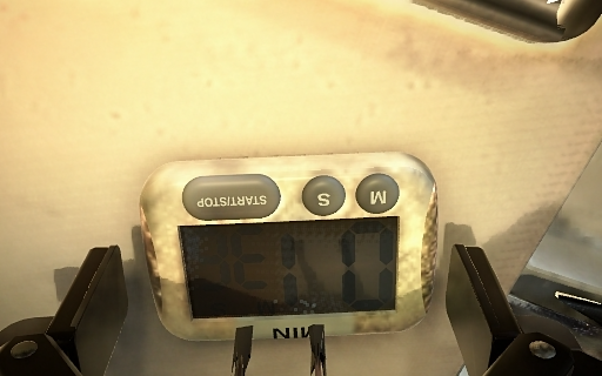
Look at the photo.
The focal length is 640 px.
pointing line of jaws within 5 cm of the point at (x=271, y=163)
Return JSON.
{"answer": true}
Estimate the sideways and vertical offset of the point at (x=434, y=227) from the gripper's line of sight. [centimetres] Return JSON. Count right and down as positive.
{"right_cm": 4.2, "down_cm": -0.4}
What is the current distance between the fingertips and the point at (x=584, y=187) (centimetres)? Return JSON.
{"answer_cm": 24.5}
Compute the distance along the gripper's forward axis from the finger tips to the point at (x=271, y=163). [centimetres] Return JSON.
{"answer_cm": 0.8}
